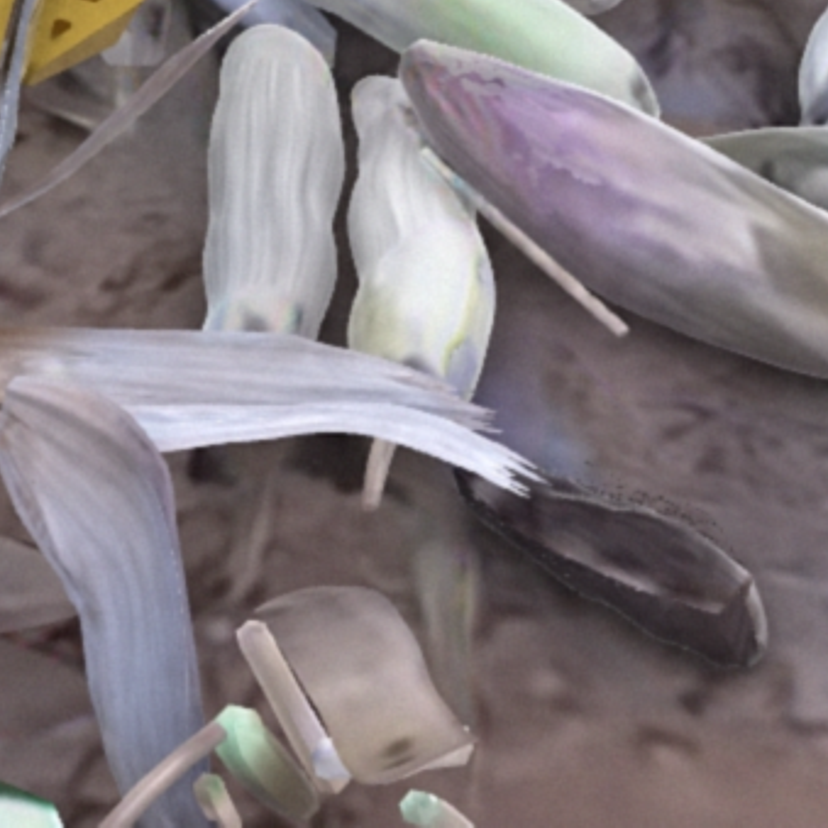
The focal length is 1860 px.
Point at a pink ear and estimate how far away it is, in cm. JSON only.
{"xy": [550, 179], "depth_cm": 62.5}
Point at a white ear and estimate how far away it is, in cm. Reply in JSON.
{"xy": [265, 233], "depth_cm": 63.2}
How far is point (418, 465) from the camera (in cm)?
59.5
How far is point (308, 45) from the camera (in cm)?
72.7
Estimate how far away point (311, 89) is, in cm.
69.9
